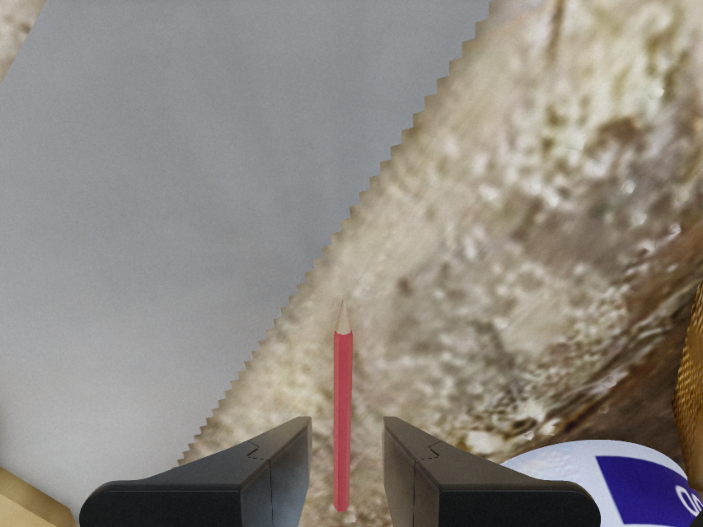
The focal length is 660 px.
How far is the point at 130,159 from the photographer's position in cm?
15.4

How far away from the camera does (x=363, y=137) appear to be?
153 millimetres

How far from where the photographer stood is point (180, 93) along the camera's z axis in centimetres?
14.5

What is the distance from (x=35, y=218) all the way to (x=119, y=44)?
0.052m

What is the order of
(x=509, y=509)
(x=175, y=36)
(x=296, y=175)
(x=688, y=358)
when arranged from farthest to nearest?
(x=688, y=358)
(x=296, y=175)
(x=175, y=36)
(x=509, y=509)

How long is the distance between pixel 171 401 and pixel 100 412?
2.3 cm

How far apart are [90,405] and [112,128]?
0.313ft

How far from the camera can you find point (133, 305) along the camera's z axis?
180 mm

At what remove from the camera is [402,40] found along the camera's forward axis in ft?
0.460

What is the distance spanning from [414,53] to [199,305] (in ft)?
0.291

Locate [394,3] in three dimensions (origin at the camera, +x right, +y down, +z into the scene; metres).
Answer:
(0.009, -0.054, 0.136)

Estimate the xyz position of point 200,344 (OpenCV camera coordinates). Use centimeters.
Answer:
(-4.4, 2.3, 19.0)

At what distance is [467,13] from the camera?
137mm

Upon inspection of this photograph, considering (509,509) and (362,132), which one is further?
(362,132)

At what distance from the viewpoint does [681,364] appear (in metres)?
0.212

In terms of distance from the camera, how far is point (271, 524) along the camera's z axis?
138 mm

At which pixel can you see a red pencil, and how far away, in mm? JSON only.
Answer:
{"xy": [339, 482], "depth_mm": 241}

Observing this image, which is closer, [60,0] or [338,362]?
[60,0]
